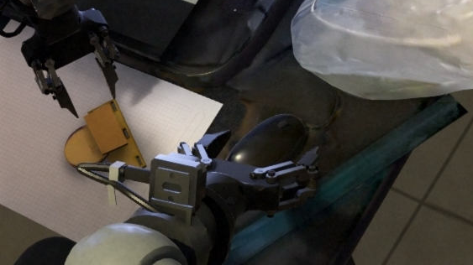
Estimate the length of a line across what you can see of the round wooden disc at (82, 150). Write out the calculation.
Actual size ≈ 3.8 cm
Opposite edges: (68, 162), (95, 140)
Size in pixels = √((95 - 68)² + (162 - 140)²) = 35 px
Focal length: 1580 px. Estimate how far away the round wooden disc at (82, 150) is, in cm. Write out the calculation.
Distance = focal length · actual size / size in pixels = 1580 · 3.8 / 35 = 171.5 cm
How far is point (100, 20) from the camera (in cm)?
165.1
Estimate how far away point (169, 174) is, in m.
1.270
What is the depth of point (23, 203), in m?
1.733
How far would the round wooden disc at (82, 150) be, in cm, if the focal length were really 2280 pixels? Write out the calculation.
Distance = focal length · actual size / size in pixels = 2280 · 3.8 / 35 = 247.5 cm
